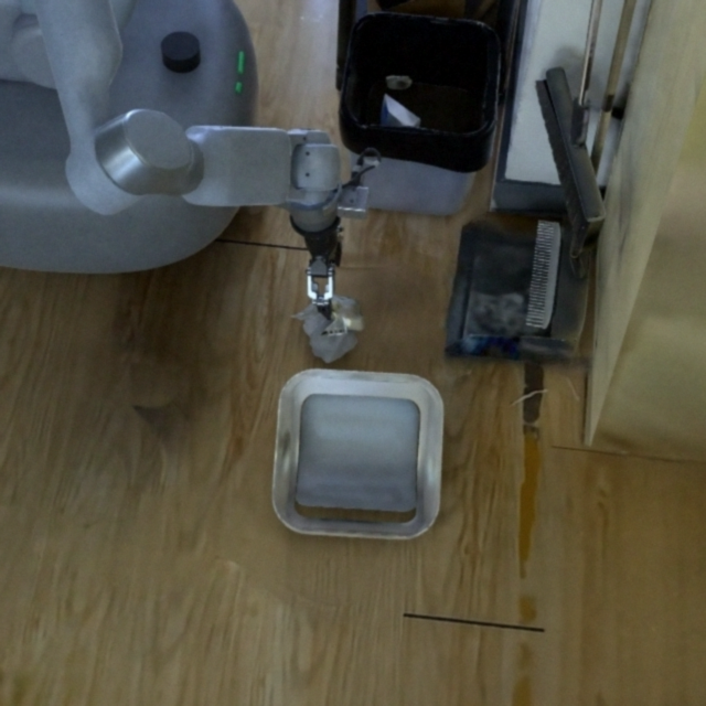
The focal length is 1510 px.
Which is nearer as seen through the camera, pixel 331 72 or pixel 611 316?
pixel 611 316

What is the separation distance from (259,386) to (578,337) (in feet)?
1.644

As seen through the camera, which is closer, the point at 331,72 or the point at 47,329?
the point at 47,329

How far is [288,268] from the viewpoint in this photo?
2476 millimetres

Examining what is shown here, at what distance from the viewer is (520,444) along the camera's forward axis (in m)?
2.315

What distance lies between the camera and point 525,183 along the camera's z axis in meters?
2.433

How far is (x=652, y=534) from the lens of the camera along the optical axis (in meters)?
2.240

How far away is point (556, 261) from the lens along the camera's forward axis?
239.1 cm

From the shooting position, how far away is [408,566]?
2202mm

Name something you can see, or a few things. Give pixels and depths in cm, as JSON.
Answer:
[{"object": "crumpled scrap", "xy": [335, 340], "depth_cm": 233.2}, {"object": "dustpan", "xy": [492, 298], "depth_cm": 245.1}, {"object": "broom", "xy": [577, 178], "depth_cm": 208.4}]

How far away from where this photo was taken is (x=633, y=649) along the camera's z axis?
214.4 centimetres

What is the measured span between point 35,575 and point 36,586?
0.017m

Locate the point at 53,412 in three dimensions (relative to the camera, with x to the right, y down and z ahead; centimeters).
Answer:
(-46.1, 9.1, 232.2)

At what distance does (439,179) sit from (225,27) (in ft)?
1.377

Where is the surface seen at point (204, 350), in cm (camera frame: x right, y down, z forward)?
(-23.5, -0.4, 238.8)

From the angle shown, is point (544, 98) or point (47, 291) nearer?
point (544, 98)

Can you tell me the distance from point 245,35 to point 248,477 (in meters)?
0.717

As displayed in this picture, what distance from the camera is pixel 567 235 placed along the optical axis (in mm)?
2425
